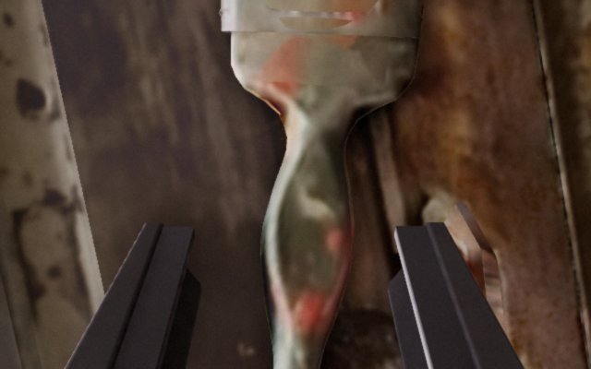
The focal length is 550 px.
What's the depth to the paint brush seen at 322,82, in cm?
around 13.9 cm

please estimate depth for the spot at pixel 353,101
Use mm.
around 140 mm

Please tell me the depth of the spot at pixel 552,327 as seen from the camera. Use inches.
around 6.2 in

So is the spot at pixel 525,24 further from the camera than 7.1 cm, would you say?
yes

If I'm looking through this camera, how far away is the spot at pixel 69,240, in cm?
around 16.3 cm

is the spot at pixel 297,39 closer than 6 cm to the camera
no

